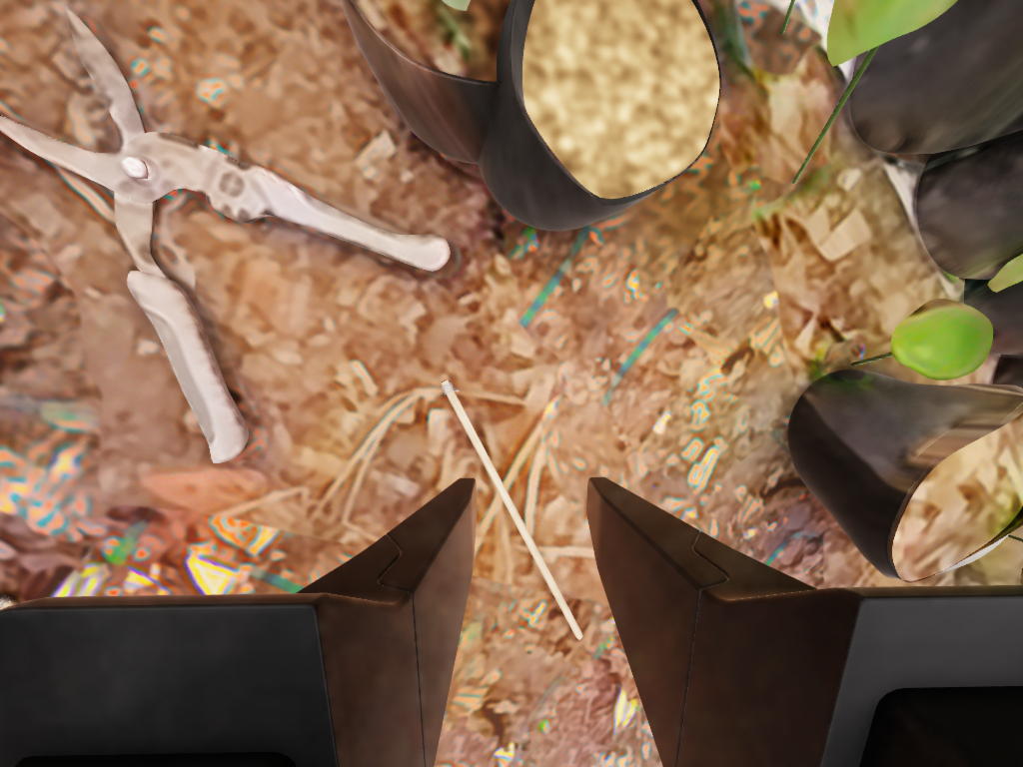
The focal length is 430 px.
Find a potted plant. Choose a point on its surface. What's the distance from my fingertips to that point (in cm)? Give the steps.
Where the fingertips would meet: at (531, 498), depth: about 10.9 cm
Potted plant: at (877, 449), depth: about 23.8 cm
Forward = object depth - fingertip depth = 23.8 - 10.9 = 12.9 cm
Right of the fingertips: about 19.6 cm
Down from the fingertips: about 0.8 cm
Total distance = sqrt(forward^2 + right^2 + down^2) = sqrt(12.9^2 + 19.6^2 + 0.8^2) = 23.5 cm
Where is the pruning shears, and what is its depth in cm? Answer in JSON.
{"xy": [163, 303], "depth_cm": 20.3}
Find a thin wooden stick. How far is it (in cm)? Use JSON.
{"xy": [451, 395], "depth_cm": 26.2}
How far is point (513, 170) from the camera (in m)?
0.187
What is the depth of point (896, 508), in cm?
20.7
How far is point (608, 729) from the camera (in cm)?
34.9
